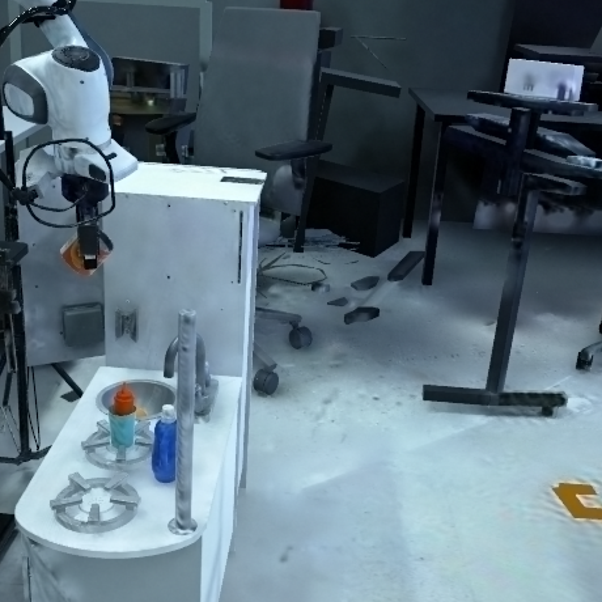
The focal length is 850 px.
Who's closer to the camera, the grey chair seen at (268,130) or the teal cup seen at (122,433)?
The teal cup.
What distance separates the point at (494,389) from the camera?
2.63 meters.
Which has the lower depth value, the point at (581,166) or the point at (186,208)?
The point at (186,208).
